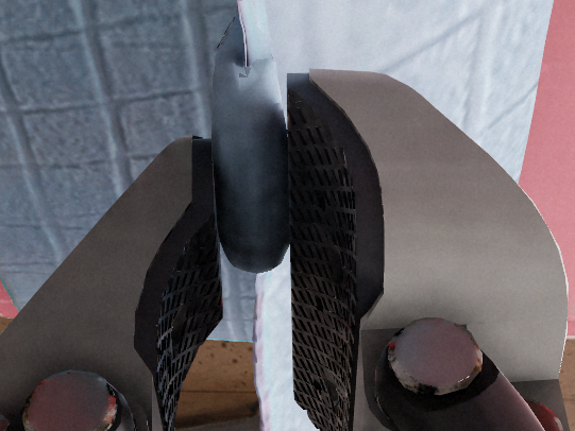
[request] depth from camera for point x=441, y=379
Measure in m. Round it.
[reply] Approximately 0.08 m.
[request] Q: distance between point x=121, y=50 and point x=441, y=379 (m)? Round it.
[reply] Approximately 0.25 m.
[request] Is point x=401, y=358 farther from the camera than point x=139, y=291?
[reply] No.
[request] Is distance camera to point x=222, y=86 smaller than 0.084 m?
[reply] No.
